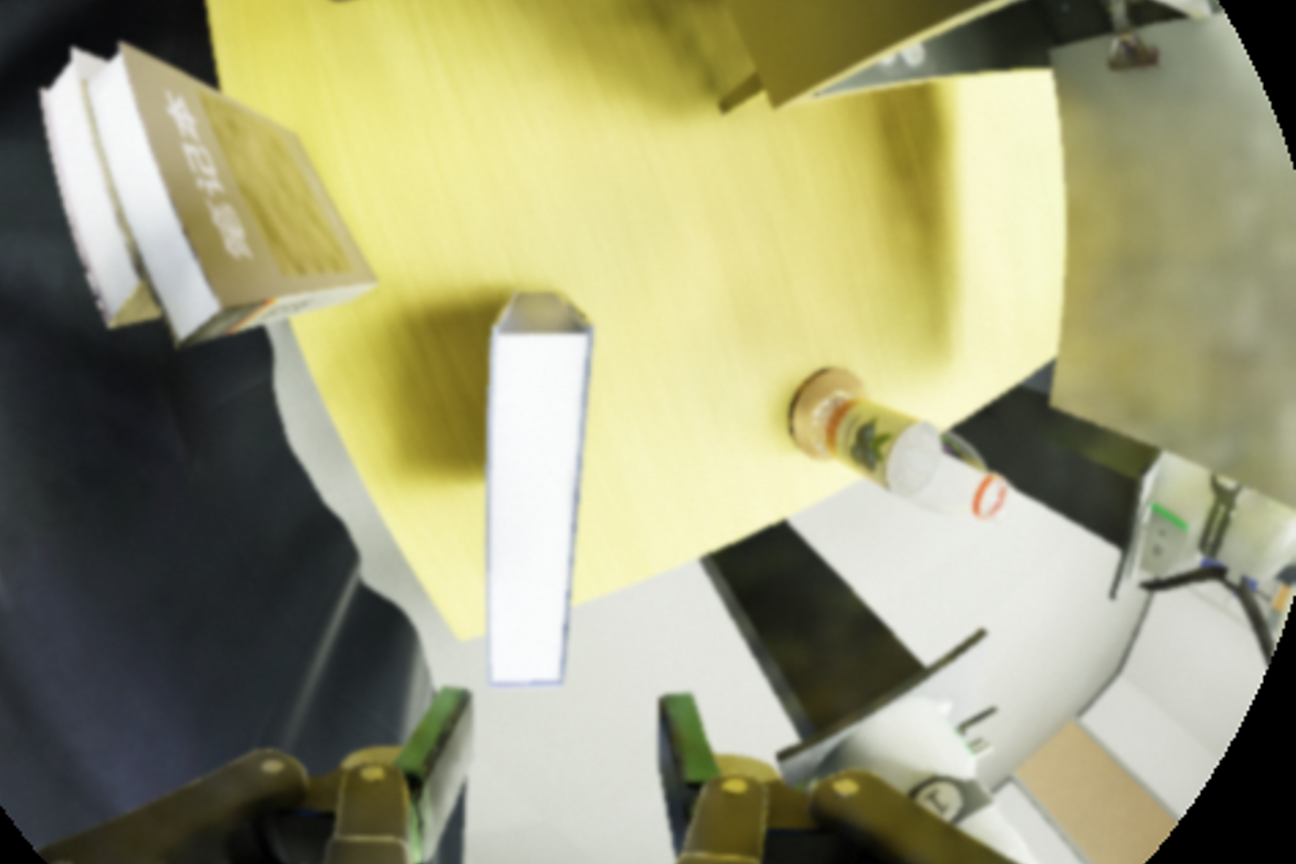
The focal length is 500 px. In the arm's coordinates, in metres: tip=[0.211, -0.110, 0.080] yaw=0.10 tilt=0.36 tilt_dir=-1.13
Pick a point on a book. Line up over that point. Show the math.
Book: pixel (556, 351)
Spot straight below the gripper: (548, 554)
Error right in the image ≈ 0.006 m
Error up in the image ≈ 0.082 m
Image right, in the arm's axes = (cos(yaw), sin(yaw)) = (cos(0.10), sin(0.10)) = (0.995, 0.100)
Image up, in the arm's axes = (-sin(yaw), cos(yaw)) = (-0.100, 0.995)
Move = error right × image right + error up × image up = 0.006 × (0.995, 0.100) + 0.082 × (-0.100, 0.995) = (-0.002, 0.082) m
New position = tip + move = (0.211, -0.110) + (-0.002, 0.082) = (0.209, -0.028) m
Length of the move = √((-0.002)² + 0.082²) = 0.082 m
Lined up before the move (within 0.02 m)? 0.082 ≥ 0.02, so no
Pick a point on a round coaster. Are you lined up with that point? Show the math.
Round coaster: pixel (832, 375)
Spot straight below the gripper: (548, 554)
Error right in the image ≈ 0.280 m
Error up in the image ≈ 0.015 m
Image right, in the arm's axes = (cos(yaw), sin(yaw)) = (cos(0.10), sin(0.10)) = (0.995, 0.100)
Image up, in the arm's axes = (-sin(yaw), cos(yaw)) = (-0.100, 0.995)
Move = error right × image right + error up × image up = 0.280 × (0.995, 0.100) + 0.015 × (-0.100, 0.995) = (0.277, 0.043) m
New position = tip + move = (0.211, -0.110) + (0.277, 0.043) = (0.488, -0.067) m
Length of the move = √(0.277² + 0.043²) = 0.280 m
Lined up (within 0.02 m)? 0.280 ≥ 0.02, so no
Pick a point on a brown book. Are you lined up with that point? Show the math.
Brown book: pixel (220, 165)
Spot straight below the gripper: (548, 554)
Error right in the image ≈ -0.170 m
Error up in the image ≈ 0.179 m
Image right, in the arm's axes = (cos(yaw), sin(yaw)) = (cos(0.10), sin(0.10)) = (0.995, 0.100)
Image up, in the arm's axes = (-sin(yaw), cos(yaw)) = (-0.100, 0.995)
Move = error right × image right + error up × image up = -0.170 × (0.995, 0.100) + 0.179 × (-0.100, 0.995) = (-0.187, 0.161) m
New position = tip + move = (0.211, -0.110) + (-0.187, 0.161) = (0.024, 0.051) m
Length of the move = √((-0.187)² + 0.161²) = 0.247 m
Lined up (within 0.02 m)? 0.247 ≥ 0.02, so no
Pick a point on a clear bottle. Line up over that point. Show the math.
Clear bottle: pixel (947, 488)
Spot straight below the gripper: (548, 554)
Error right in the image ≈ 0.266 m
Error up in the image ≈ -0.023 m, ignoring height (the point only appears above the landing spot because of the viewpoint)
Image right, in the arm's axes = (cos(yaw), sin(yaw)) = (cos(0.10), sin(0.10)) = (0.995, 0.100)
Image up, in the arm's axes = (-sin(yaw), cos(yaw)) = (-0.100, 0.995)
Move = error right × image right + error up × image up = 0.266 × (0.995, 0.100) + (-0.023) × (-0.100, 0.995) = (0.267, 0.004) m
New position = tip + move = (0.211, -0.110) + (0.267, 0.004) = (0.478, -0.106) m
Length of the move = √(0.267² + 0.004²) = 0.267 m
Lined up before the move (within 0.02 m)? 0.267 ≥ 0.02, so no
